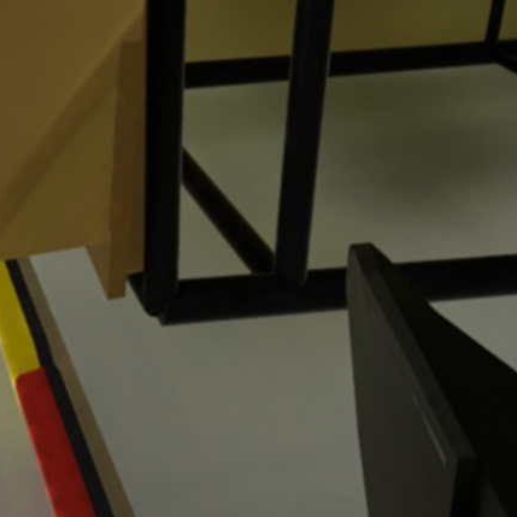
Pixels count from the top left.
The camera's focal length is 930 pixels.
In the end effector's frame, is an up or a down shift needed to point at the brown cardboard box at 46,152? down
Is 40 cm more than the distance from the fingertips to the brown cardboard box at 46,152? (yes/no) yes
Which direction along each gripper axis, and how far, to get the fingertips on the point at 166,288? 0.8 cm right, 13.3 cm down, 24.2 cm forward
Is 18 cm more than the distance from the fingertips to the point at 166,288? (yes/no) no
